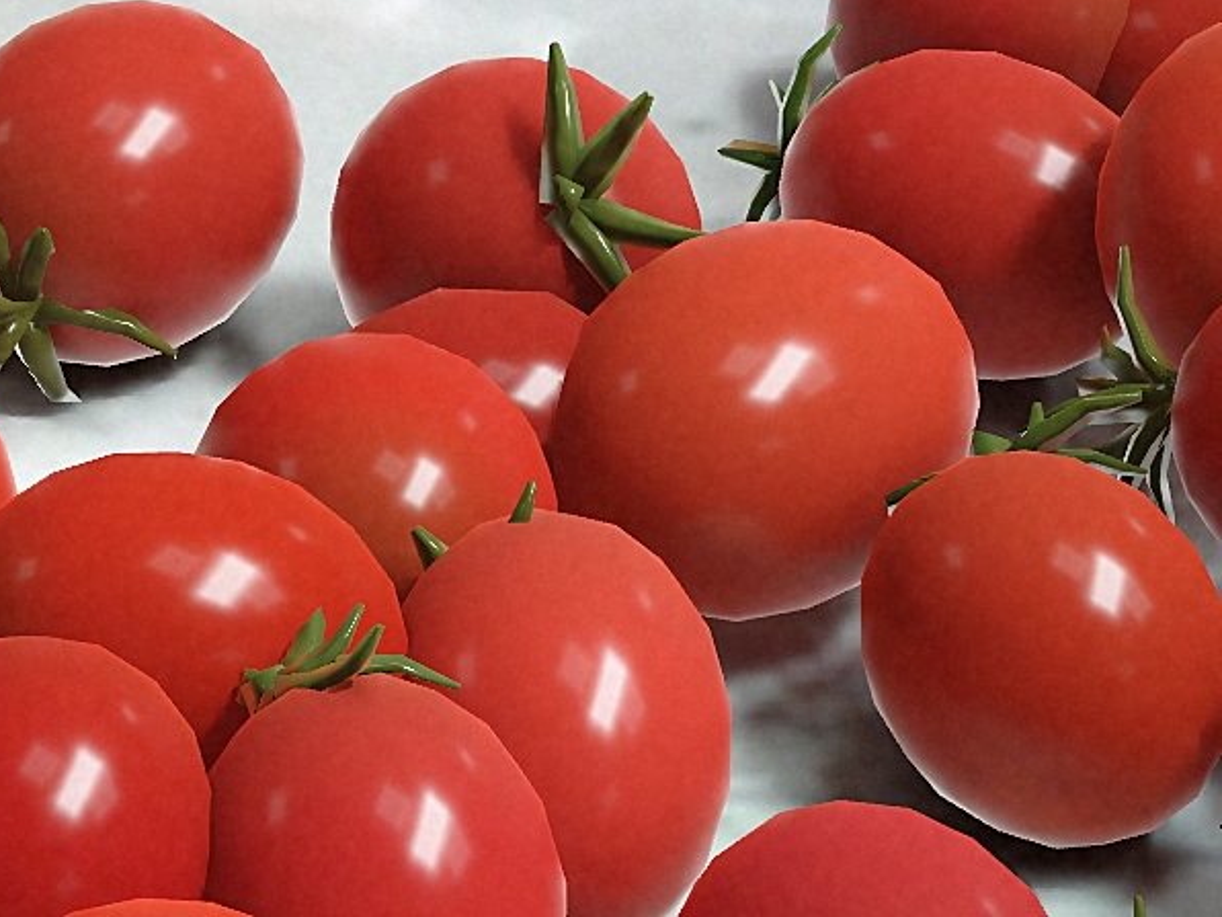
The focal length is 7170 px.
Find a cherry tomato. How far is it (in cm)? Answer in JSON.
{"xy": [983, 583], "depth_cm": 46.9}
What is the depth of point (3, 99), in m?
0.513
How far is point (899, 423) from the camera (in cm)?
48.7
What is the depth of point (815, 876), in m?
0.428
